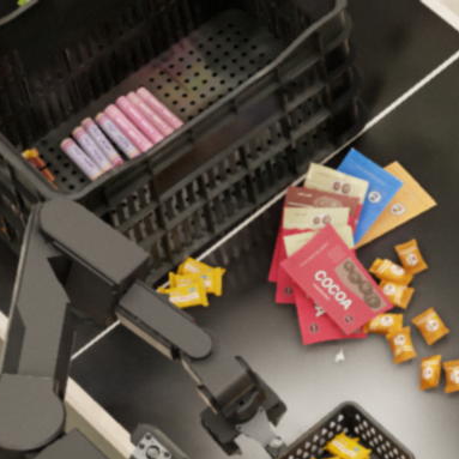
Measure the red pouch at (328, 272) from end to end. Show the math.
True size ≈ 15.3 cm
Edges: (305, 244), (368, 321)
Size in pixels = sqrt((368 - 305)^2 + (321 - 244)^2) = 99 px
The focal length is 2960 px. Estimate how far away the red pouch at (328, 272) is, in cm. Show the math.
Distance from the camera = focal length * true size / size in pixels = 2960 * 15.3 / 99 = 457.5 cm
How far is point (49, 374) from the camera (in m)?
4.001
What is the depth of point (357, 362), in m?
4.512
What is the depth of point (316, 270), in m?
4.545
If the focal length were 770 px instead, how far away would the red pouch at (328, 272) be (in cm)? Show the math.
Distance from the camera = focal length * true size / size in pixels = 770 * 15.3 / 99 = 119.0 cm
